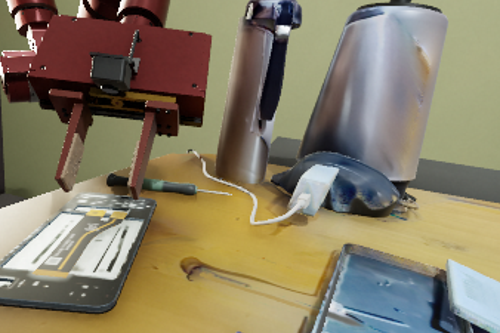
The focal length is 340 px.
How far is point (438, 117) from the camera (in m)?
1.53
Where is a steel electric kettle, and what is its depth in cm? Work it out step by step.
Pixel: (392, 117)
Edges: (330, 66), (431, 104)
Apparent size = sqrt((431 - 330)**2 + (104 - 66)**2) = 108 px
Actual size ~ 12.1 cm
Depth = focal length * actual size / apparent size = 340 * 12.1 / 108 = 38.1 cm
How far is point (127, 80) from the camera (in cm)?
25.2
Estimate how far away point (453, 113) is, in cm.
151.4
